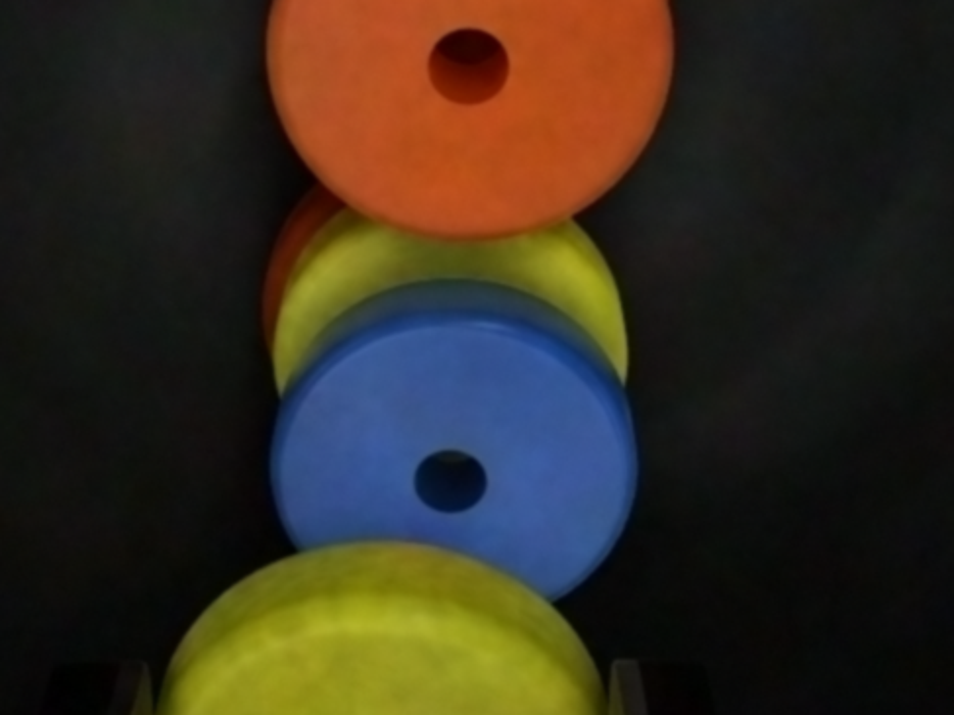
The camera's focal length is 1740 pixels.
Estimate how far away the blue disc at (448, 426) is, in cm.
17.4
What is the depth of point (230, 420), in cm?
20.7
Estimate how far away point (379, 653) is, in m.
0.13
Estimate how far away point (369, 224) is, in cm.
17.6
